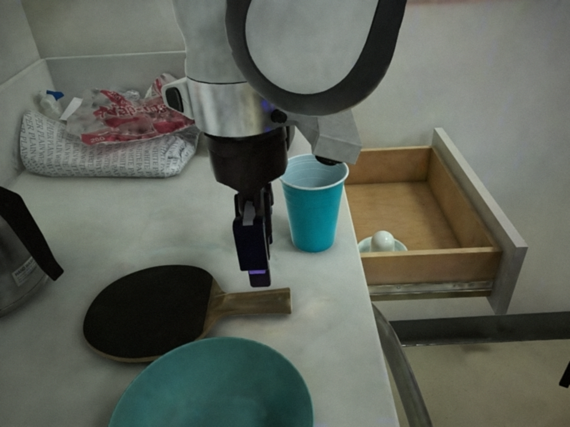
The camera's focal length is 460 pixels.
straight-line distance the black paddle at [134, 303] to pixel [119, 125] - 40.3 centimeters.
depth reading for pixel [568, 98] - 107.8 centimeters.
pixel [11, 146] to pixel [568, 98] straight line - 121.6 centimeters.
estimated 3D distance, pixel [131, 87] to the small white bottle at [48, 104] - 18.0 centimeters.
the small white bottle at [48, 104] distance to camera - 94.5 centimeters.
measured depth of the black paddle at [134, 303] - 56.6 centimeters.
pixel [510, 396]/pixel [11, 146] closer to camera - Pixel [11, 146].
